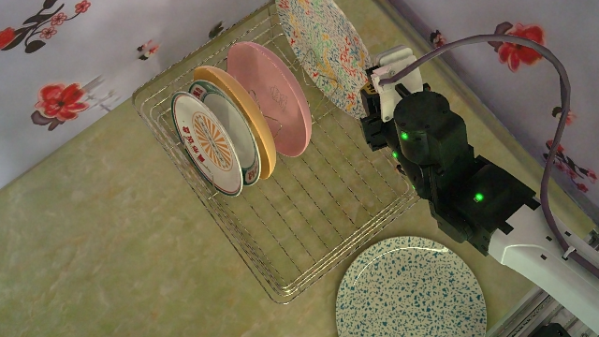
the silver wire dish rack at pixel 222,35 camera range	788 mm
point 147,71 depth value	840 mm
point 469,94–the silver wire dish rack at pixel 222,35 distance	462 mm
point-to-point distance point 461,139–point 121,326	607 mm
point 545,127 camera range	869 mm
